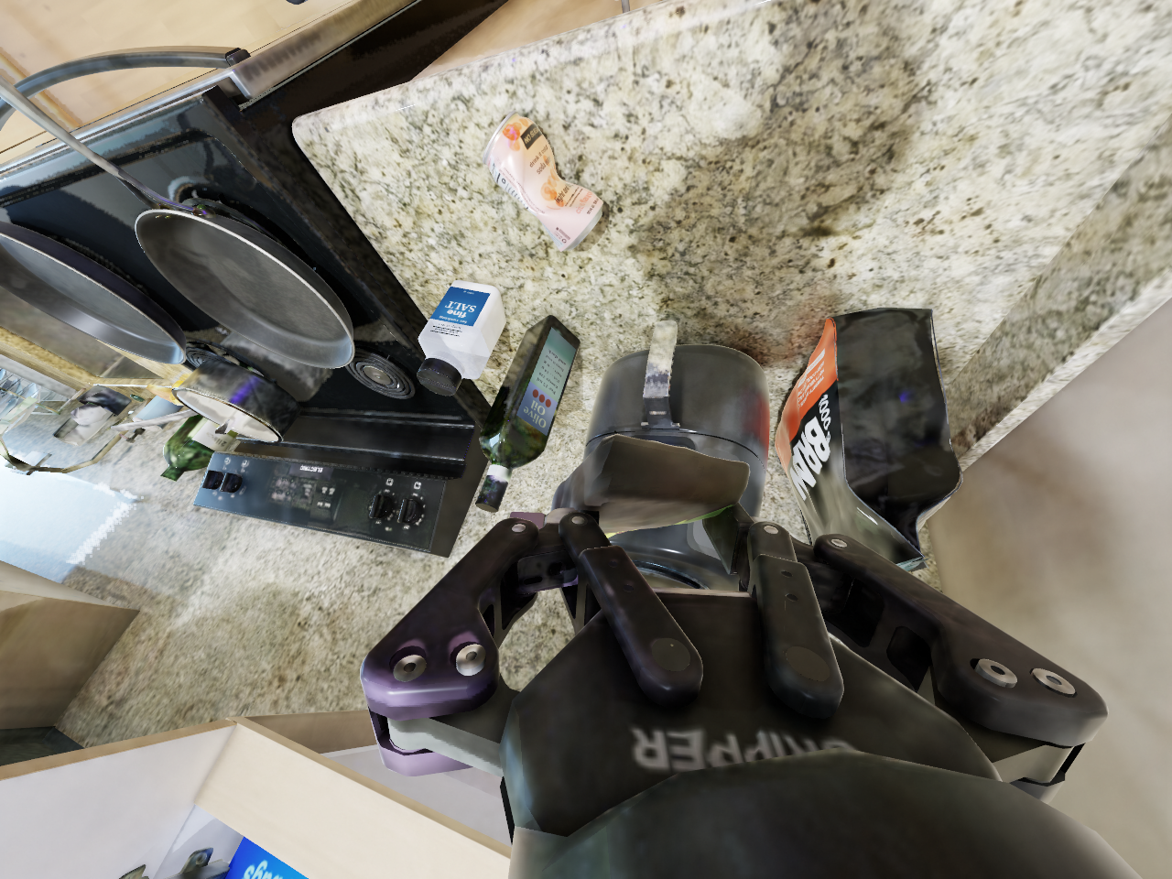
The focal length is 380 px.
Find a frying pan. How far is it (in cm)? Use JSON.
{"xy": [90, 298], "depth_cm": 73.4}
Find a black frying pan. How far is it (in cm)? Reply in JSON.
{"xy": [206, 274], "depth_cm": 58.4}
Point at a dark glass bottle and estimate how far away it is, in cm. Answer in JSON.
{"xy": [521, 411], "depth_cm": 49.6}
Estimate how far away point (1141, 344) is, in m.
0.306
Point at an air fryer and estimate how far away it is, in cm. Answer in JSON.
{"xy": [654, 380], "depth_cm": 45.1}
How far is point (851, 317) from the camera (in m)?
0.464
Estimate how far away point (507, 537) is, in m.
0.111
